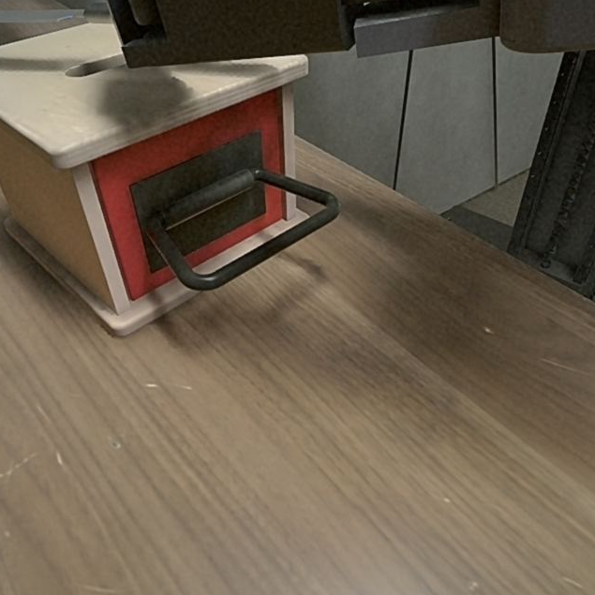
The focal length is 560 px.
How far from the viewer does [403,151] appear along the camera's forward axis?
1.62m

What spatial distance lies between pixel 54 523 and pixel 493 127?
189.0 cm

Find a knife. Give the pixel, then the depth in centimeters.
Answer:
(103,12), 27.6 centimeters

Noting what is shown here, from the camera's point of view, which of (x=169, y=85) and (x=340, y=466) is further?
(x=169, y=85)

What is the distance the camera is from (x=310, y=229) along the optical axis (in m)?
0.29

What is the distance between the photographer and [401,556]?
0.21 meters

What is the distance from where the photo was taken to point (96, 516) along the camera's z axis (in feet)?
0.74

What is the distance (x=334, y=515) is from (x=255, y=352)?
9.8 centimetres

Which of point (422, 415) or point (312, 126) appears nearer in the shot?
point (422, 415)

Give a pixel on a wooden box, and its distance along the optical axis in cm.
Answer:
(63,108), 26.0 cm

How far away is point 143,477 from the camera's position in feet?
0.79

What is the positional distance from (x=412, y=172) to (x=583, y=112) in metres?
0.87

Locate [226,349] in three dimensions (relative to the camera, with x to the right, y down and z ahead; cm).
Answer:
(-3.8, 2.7, 29.6)

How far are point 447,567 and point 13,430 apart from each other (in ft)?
0.66

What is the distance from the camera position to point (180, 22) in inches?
7.66

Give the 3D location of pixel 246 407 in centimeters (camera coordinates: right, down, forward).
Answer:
(-2.4, 5.3, 26.7)

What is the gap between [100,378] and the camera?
0.927ft

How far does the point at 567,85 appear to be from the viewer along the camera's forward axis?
81.2 cm

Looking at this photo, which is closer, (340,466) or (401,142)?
(340,466)
